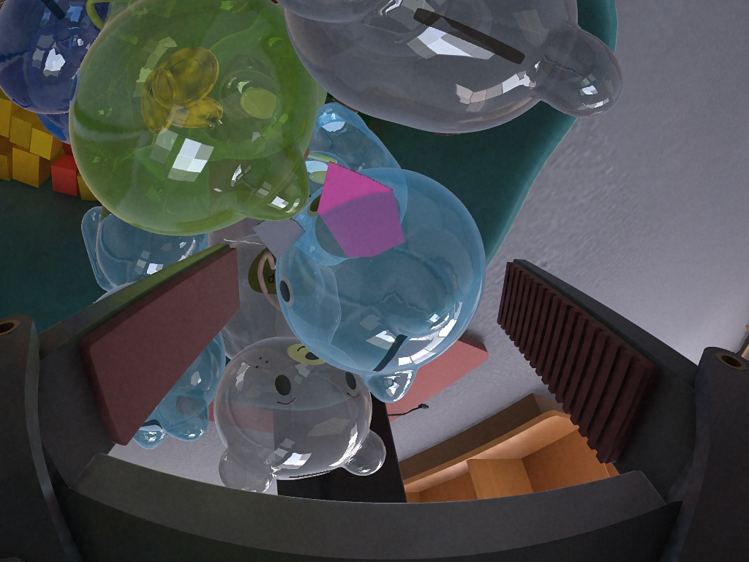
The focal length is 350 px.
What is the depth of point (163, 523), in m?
0.018
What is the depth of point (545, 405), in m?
0.972
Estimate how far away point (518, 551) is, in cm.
1.8
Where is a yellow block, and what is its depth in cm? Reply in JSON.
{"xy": [25, 162], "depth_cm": 18.9}
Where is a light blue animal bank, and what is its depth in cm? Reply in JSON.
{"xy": [380, 281], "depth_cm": 10.2}
